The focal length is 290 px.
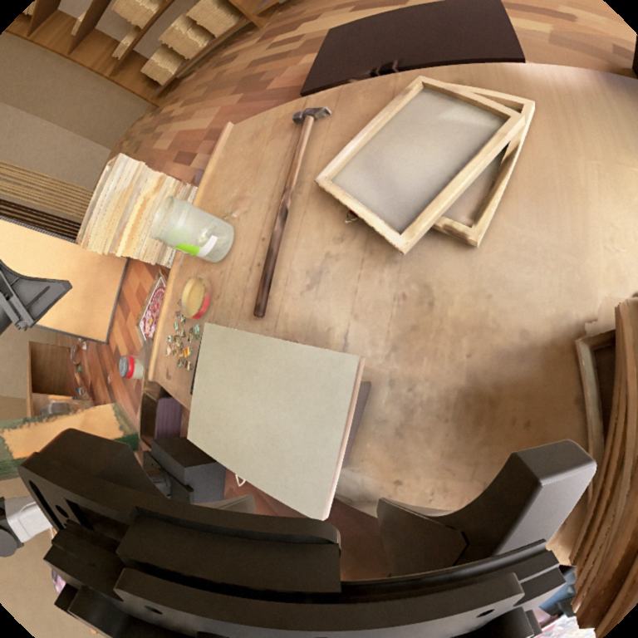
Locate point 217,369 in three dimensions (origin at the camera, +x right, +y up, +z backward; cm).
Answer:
(-12.1, -6.0, -33.3)

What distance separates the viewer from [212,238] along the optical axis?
1.369 ft

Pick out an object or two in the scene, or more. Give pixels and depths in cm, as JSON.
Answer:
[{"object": "long dark brown rod", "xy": [286, 202], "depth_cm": 38.7}]

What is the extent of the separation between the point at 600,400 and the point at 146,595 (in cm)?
29.1

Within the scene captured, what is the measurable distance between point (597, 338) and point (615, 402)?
0.058 m

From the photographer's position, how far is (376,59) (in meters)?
0.396

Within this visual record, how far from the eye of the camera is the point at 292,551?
2.9 centimetres

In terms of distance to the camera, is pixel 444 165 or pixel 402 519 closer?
pixel 402 519

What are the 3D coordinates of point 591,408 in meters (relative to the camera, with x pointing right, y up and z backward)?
(0.225, -0.074, -0.162)

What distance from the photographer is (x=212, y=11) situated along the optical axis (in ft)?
2.818

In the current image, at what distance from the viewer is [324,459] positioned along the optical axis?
23.8cm

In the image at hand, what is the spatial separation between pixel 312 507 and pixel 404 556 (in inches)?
6.88

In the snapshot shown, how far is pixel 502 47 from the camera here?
10.35 inches

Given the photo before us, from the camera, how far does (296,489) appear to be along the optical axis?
24.7 cm

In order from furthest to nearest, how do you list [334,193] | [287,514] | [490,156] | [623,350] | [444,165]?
[287,514], [334,193], [444,165], [490,156], [623,350]

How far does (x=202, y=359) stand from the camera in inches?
13.88

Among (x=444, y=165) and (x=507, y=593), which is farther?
(x=444, y=165)

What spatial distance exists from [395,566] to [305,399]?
17.7cm
